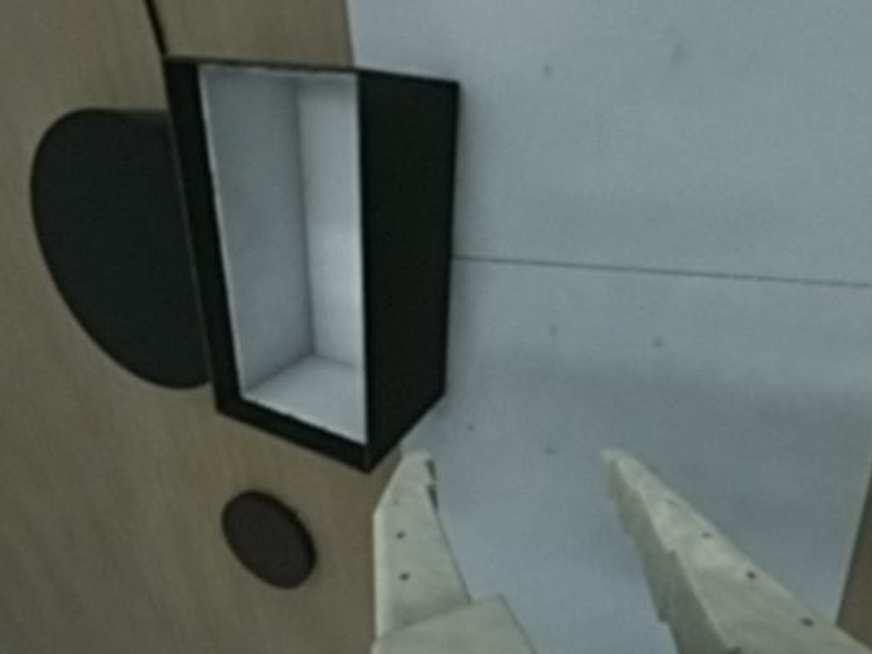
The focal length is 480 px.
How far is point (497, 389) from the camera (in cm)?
23.3
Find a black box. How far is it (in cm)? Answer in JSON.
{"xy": [366, 204], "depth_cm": 15.2}
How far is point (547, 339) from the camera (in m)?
0.214
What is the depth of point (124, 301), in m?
0.259
